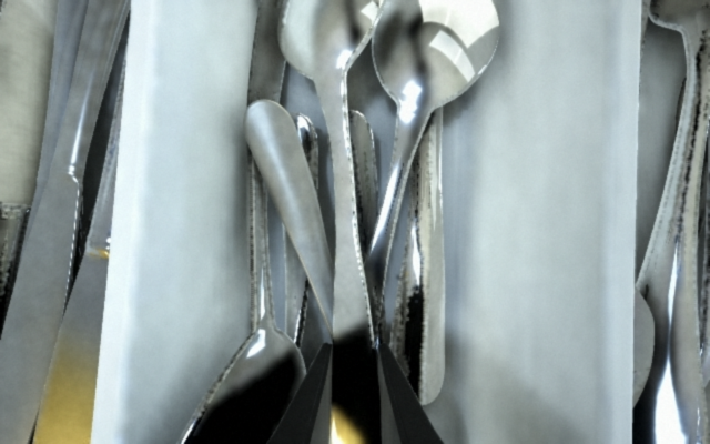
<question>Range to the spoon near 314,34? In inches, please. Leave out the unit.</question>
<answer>2.4</answer>
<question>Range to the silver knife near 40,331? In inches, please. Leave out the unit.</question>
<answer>2.8</answer>
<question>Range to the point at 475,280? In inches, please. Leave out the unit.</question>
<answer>2.9</answer>
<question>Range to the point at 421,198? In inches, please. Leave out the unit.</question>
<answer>2.9</answer>
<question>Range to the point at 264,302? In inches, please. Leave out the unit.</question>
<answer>2.3</answer>
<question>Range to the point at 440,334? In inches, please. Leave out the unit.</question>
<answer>2.9</answer>
